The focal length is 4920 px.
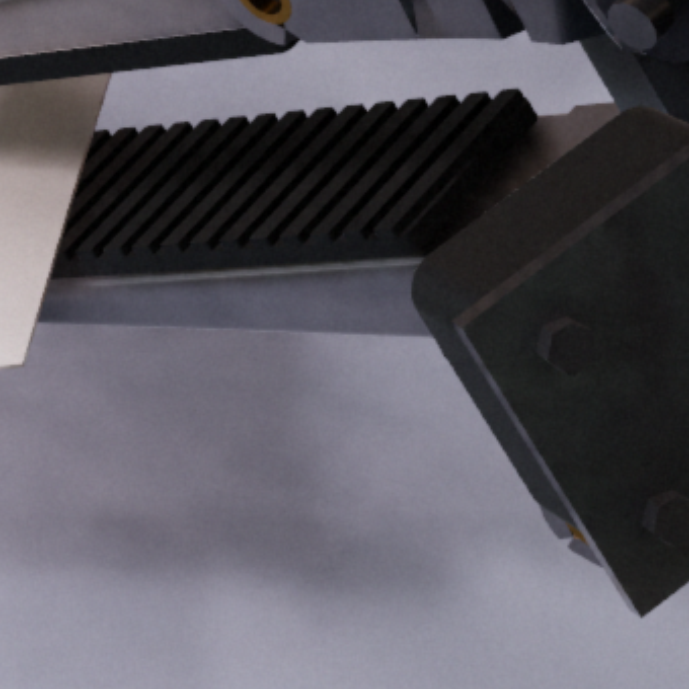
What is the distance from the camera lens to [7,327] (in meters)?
0.454

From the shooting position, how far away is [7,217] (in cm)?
46.4

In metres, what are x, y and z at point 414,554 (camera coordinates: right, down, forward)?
(0.007, 0.021, 0.491)

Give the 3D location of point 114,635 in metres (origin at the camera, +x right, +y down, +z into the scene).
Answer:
(-0.023, 0.029, 0.483)

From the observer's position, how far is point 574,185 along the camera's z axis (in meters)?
0.359

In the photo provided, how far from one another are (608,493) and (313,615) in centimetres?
13.6

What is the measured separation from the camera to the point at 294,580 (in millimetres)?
488

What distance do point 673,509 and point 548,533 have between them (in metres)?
0.140

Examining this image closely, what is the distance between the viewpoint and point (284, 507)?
494 mm

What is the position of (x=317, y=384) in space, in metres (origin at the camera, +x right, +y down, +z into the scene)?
(-0.003, 0.004, 0.504)

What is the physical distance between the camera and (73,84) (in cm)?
47.3

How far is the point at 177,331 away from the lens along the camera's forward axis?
0.507m

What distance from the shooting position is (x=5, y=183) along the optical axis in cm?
46.7

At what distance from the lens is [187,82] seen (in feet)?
1.734
